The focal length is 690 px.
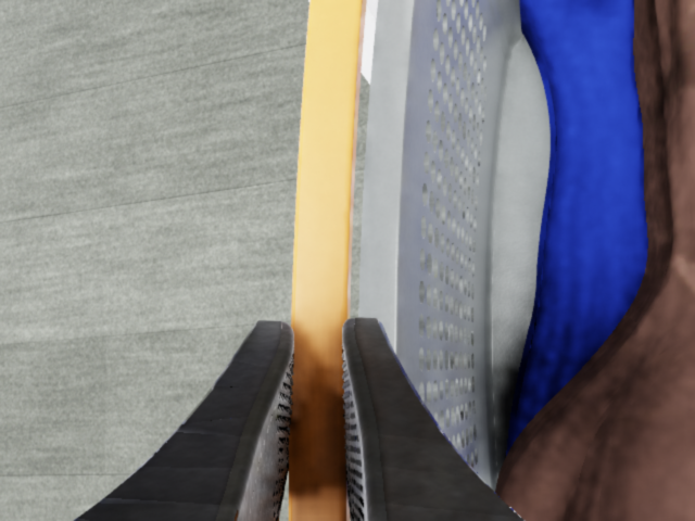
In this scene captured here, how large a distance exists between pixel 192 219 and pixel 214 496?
4.028 feet

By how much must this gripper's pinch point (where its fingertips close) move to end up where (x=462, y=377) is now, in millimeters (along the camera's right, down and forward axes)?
(51, 28, 148)

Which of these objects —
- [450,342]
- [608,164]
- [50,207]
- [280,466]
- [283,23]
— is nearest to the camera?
[280,466]

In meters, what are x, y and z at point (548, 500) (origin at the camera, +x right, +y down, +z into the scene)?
(0.068, 0.081, 0.232)

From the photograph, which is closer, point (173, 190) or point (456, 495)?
point (456, 495)

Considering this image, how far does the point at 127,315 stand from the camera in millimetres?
1285

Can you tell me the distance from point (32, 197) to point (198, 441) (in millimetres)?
1455

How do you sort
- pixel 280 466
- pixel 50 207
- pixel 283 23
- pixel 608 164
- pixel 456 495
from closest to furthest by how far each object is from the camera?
pixel 456 495
pixel 280 466
pixel 608 164
pixel 283 23
pixel 50 207

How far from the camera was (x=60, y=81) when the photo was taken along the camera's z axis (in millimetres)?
1416

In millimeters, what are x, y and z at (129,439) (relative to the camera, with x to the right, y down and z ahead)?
(-394, 323, 1246)

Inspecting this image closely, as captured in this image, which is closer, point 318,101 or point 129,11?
point 318,101

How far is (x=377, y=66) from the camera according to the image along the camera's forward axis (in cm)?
19.5

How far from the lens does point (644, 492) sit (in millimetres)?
212

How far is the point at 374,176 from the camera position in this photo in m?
0.191

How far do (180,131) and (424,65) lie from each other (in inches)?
45.79

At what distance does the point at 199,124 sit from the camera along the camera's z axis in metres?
1.296

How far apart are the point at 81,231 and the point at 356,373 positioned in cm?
134.7

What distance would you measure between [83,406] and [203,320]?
29.3 centimetres

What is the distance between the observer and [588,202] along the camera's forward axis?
1.032 ft

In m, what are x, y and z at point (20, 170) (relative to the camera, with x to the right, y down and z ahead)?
(-0.672, -0.184, 1.415)

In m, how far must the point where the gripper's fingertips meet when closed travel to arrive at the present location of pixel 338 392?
0.008

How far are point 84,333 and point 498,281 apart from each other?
1.133 metres

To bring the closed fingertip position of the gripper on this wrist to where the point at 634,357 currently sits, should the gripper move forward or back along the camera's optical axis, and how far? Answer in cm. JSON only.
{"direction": "forward", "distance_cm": 11.6}

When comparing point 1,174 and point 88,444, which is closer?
point 88,444

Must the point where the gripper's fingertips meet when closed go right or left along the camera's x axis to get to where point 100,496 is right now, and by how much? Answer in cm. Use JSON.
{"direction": "left", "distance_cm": 44.2}

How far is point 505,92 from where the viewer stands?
0.354 meters

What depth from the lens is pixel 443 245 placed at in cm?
24.6
